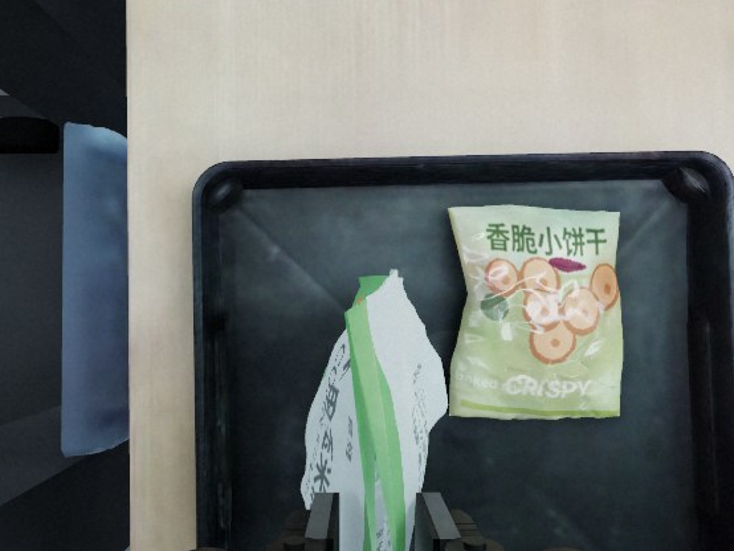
The camera is separated from the surface at 730,335 by 30.8 centimetres.
Seen from the camera, the small green snack bag located at 524,289 lies at a depth of 30.9 centimetres.
Seen from the camera, the surface at 252,191 lies at a depth of 33.4 centimetres.
The distance from the surface at 252,191 to the small green snack bag located at 524,289 is 15.6 centimetres.
distance from the surface at 415,481 to the surface at 229,21 is roughly 28.6 centimetres
From the lens, the surface at 415,481 is about 16.6 centimetres away.
